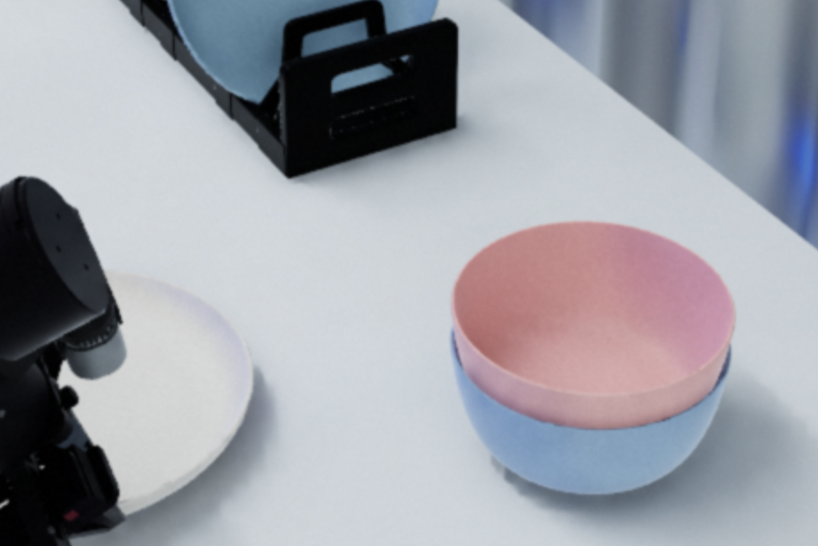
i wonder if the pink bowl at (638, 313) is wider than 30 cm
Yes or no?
No.
